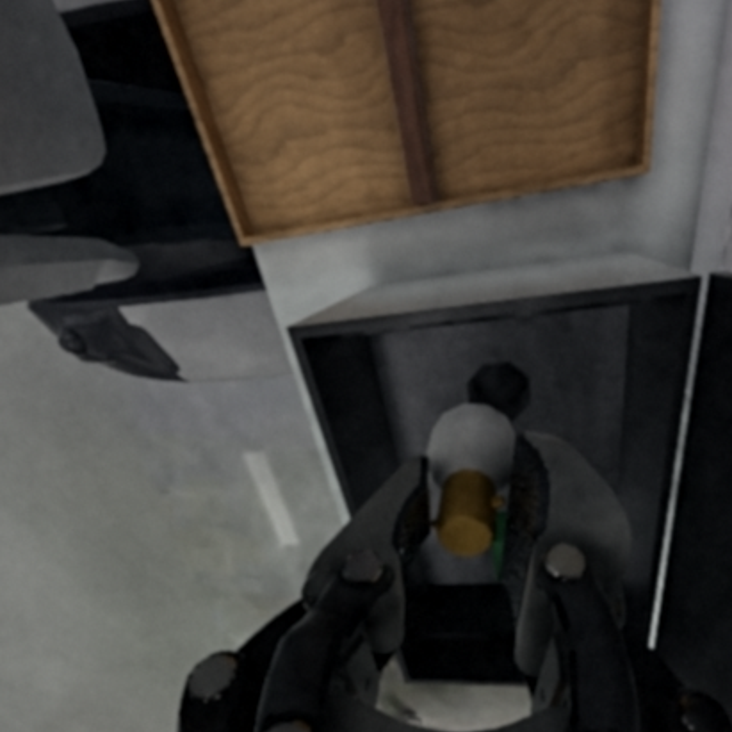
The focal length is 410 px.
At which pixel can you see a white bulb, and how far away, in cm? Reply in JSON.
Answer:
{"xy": [481, 453], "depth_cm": 11.3}

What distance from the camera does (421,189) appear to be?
7.53 inches

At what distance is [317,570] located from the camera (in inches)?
3.43

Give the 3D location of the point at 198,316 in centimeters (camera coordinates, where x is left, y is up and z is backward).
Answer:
(23.0, 5.0, -75.6)

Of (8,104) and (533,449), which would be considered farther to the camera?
(8,104)

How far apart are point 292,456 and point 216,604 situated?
0.83m

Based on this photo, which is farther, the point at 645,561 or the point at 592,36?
the point at 592,36

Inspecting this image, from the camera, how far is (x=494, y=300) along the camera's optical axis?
0.13 m

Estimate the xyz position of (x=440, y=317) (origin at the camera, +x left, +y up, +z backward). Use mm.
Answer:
(-27, 12, -134)

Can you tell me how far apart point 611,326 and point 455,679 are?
0.20 meters

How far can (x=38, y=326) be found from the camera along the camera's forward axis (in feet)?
4.52

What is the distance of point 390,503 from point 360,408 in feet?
0.29

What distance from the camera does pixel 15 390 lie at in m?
1.49

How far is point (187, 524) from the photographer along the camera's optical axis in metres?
1.49

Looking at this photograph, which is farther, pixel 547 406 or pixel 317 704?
pixel 547 406

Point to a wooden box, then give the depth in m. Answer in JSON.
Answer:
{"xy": [483, 32], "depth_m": 0.188}

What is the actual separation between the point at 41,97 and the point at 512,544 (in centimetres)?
27.6

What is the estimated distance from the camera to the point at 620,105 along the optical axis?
17.5 cm

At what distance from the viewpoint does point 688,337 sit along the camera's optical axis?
109 millimetres
